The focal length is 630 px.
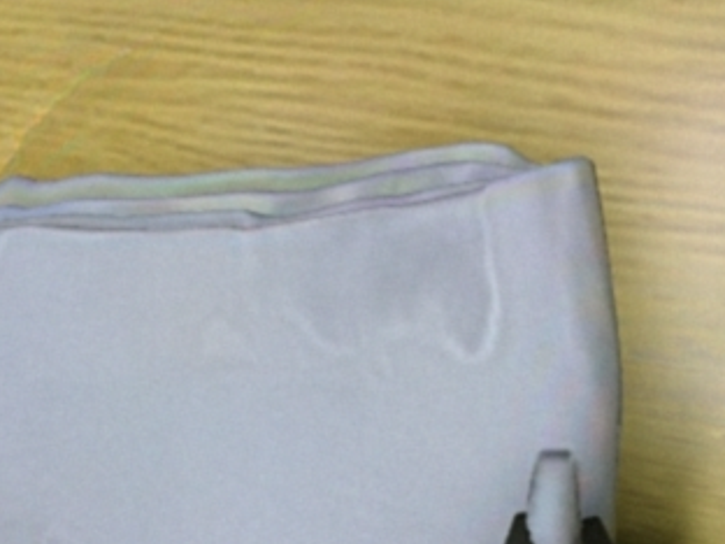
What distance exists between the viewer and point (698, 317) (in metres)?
0.128

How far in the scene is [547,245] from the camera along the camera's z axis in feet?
0.349

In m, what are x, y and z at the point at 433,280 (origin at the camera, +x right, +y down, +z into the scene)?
(0.015, 0.002, 0.118)

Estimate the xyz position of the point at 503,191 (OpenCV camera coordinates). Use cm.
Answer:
(2.6, -1.3, 11.0)

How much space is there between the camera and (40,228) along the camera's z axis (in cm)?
17.4

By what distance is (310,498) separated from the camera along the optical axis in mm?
135

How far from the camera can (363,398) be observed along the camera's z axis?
130mm

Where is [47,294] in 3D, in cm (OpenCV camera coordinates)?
(-6.8, 0.9, 17.3)

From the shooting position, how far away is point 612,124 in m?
0.141

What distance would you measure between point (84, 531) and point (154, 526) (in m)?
0.023

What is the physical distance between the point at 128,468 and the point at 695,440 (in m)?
0.132

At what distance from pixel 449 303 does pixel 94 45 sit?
14.3 centimetres

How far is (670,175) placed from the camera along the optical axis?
0.438 ft

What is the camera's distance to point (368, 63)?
172mm

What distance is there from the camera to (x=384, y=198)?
0.433ft
